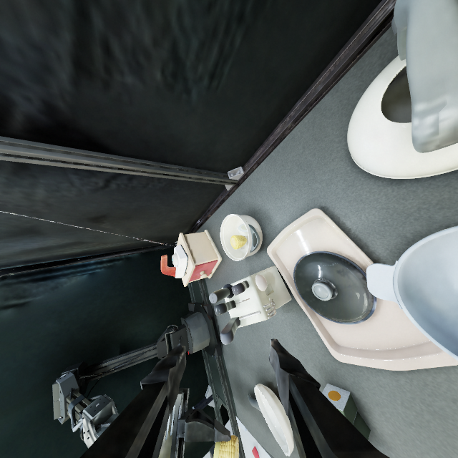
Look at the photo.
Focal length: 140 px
You're trying to reach the dark pot lid at [335, 290]. Move left or right?
right

For alignment with the wooden box at [202, 260], is a left correction of the hand required?
yes

Determine the left-right offset of the pale pink tray at [373, 340] from the fingertips. In centimetres, please. Positive means left.
-20.4

Tell me if the spot at pixel [117, 36] is further right than the fingers.
no

The spot at pixel [174, 454] closer than 20 centimeters to the fingertips?
no

fingertips to the spot at pixel [169, 452], full move in tool frame pls
In centimetres, please. Count left and up and forward as positive.
(+10.6, -32.0, +11.8)

